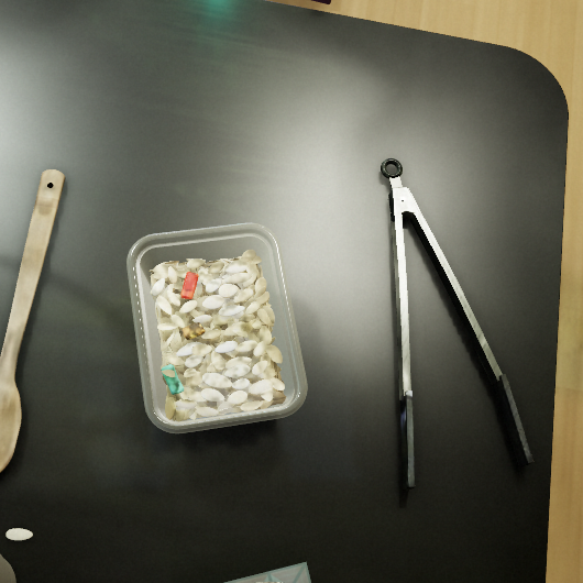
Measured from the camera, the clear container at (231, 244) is 76.4 cm away.
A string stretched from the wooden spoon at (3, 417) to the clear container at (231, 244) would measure 25.5 cm.
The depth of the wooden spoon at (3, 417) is 72.8 cm.
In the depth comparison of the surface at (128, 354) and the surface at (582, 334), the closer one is the surface at (128, 354).
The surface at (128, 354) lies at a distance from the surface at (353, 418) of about 21.8 cm.
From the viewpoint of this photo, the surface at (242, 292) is 75.3 cm away.
